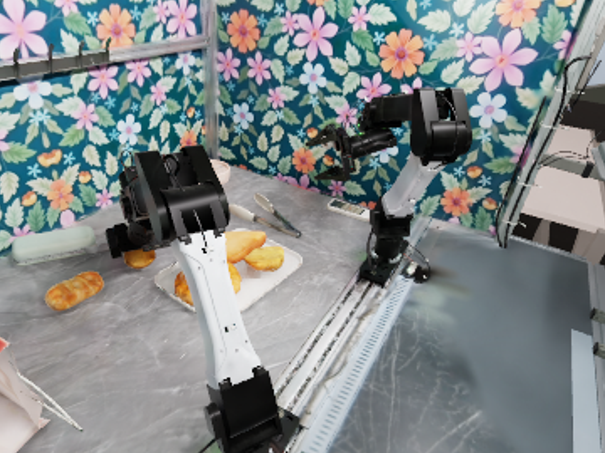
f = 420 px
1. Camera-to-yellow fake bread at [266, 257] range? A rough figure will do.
95 centimetres
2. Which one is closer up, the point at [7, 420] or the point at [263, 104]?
the point at [7, 420]
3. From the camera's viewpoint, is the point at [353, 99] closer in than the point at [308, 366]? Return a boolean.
false
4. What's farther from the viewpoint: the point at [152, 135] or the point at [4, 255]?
the point at [152, 135]
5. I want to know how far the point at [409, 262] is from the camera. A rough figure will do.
108 centimetres
